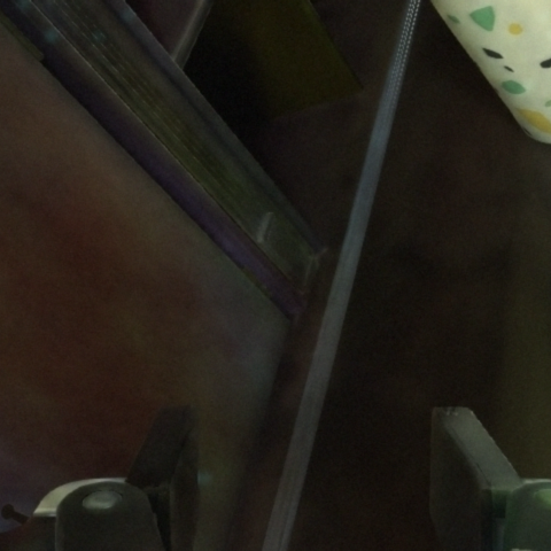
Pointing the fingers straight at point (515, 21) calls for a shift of 9 cm to the right and 11 cm up.
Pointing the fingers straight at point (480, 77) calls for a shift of 11 cm to the right and 10 cm up.
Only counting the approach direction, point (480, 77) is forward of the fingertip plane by 31 cm.
